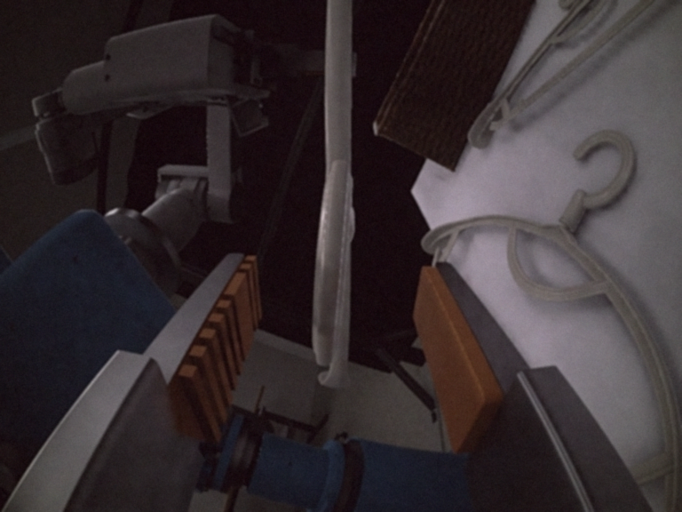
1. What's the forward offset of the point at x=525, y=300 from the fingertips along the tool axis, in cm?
I'd say 11.4cm.
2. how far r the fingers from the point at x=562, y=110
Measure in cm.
The fingertips are 28.8cm from the point at x=562, y=110.
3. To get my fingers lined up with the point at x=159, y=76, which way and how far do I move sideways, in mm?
It's 107mm left.
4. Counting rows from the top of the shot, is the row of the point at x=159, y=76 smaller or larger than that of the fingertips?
The row number is smaller for the point at x=159, y=76.
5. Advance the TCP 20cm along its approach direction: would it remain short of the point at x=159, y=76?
no
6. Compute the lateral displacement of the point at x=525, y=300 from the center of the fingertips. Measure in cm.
13.9cm right.
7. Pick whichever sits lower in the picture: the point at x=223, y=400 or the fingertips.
The point at x=223, y=400 is lower in the picture.
